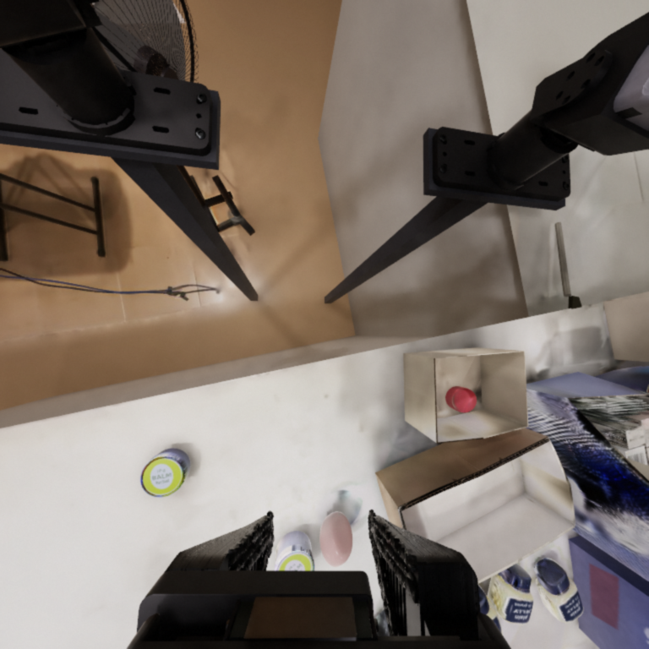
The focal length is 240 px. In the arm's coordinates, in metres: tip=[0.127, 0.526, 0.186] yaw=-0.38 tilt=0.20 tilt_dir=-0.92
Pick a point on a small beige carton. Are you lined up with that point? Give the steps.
Small beige carton: at (430, 373)
Going straight down, the gripper lands at: (304, 439)
Offset right in the image ≈ 0.122 m
Offset up in the image ≈ 0.081 m
Image right, in the arm's axes = (cos(yaw), sin(yaw)) = (cos(-0.38), sin(-0.38)) = (0.929, -0.371)
Image up, in the arm's axes = (-sin(yaw), cos(yaw)) = (0.371, 0.929)
Move = offset right × image right + offset up × image up = 0.122 × (0.929, -0.371) + 0.081 × (0.371, 0.929) = (0.143, 0.030) m
Goal = tip + move = (0.127, 0.526) + (0.143, 0.030) = (0.270, 0.556) m
Length of the move = √(0.143² + 0.030²) = 0.146 m
Lined up (within 0.02 m)? 0.146 ≥ 0.02, so no
